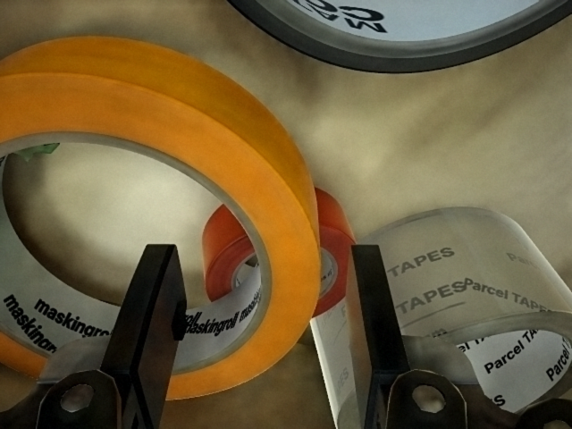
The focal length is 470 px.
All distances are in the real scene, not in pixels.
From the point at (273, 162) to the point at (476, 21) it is 4.6 cm.
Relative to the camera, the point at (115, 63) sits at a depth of 9.6 cm.
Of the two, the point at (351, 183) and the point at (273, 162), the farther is the point at (351, 183).
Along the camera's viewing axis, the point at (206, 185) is 10.3 cm out.
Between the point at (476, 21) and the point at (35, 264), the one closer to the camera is the point at (476, 21).
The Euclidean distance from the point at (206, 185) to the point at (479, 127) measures 9.9 cm.
